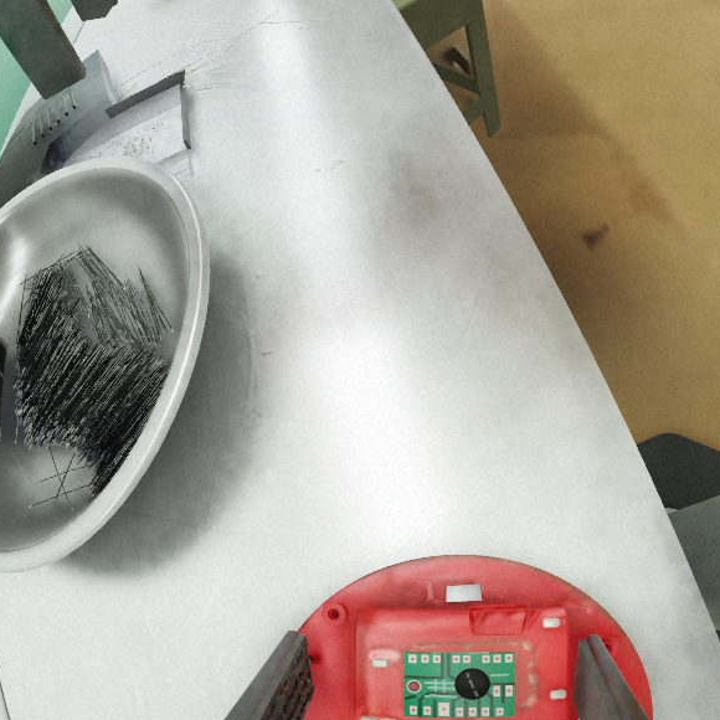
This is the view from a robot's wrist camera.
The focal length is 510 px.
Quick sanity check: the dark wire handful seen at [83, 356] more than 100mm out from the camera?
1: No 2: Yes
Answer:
2
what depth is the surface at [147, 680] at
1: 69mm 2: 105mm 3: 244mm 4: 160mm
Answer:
4
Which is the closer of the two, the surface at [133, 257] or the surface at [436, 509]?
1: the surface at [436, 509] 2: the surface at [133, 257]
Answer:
1
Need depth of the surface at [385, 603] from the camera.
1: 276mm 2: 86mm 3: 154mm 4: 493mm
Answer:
3
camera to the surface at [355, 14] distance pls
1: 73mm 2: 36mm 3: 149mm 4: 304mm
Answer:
4
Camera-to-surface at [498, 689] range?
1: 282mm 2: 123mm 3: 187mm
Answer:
2
